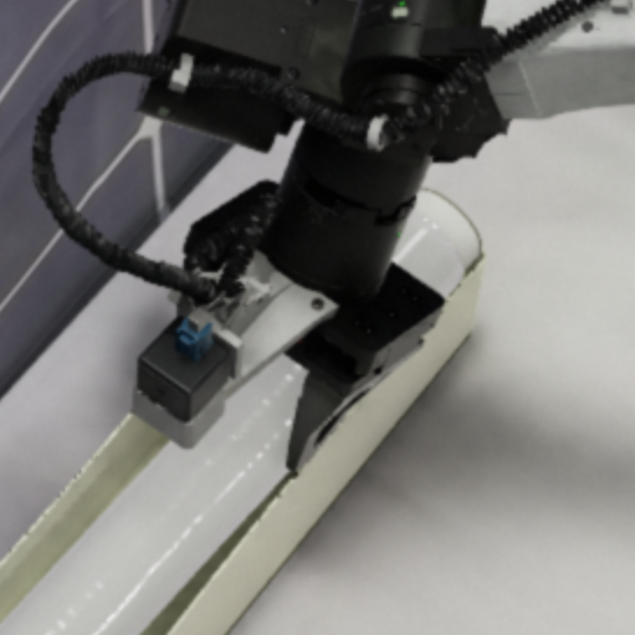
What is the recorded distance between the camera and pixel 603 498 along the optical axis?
206.4 centimetres

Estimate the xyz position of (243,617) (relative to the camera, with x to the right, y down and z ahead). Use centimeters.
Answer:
(-3.4, 13.6, 202.6)

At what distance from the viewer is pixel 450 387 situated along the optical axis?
2091 mm

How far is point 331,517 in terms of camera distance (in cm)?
205.4

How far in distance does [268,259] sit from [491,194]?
0.254 meters

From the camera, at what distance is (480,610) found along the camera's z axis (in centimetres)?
203.2

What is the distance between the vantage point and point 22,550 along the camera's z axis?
77.65 inches

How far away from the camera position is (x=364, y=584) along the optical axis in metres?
2.037

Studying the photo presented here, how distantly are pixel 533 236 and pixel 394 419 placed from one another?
13.0 cm

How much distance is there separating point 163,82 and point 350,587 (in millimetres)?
296

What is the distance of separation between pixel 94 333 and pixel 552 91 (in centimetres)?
37.7

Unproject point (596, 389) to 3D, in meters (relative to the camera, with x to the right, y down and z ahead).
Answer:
(0.131, 0.034, 2.093)

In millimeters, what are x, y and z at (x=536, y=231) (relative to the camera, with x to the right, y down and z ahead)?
(105, -41, 2137)

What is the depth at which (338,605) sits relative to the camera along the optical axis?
2031 millimetres

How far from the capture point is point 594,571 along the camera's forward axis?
80.49 inches

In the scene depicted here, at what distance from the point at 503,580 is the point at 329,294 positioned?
200mm

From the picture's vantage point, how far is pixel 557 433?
2.081 metres
